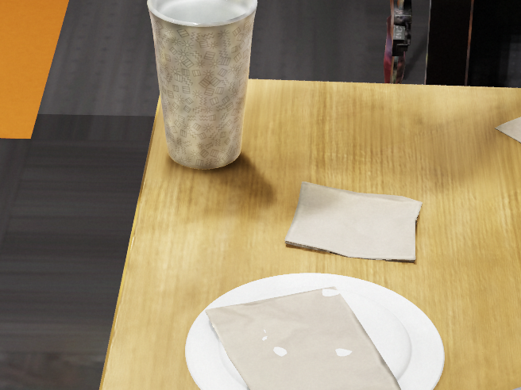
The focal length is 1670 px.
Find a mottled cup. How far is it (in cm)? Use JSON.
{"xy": [191, 70], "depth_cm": 137.0}
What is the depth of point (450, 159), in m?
1.458
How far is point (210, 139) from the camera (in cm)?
141.3
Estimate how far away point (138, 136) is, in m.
2.990
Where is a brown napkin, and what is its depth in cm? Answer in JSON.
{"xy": [305, 377], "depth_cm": 118.2}
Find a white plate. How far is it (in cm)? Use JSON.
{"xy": [380, 310], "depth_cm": 125.2}
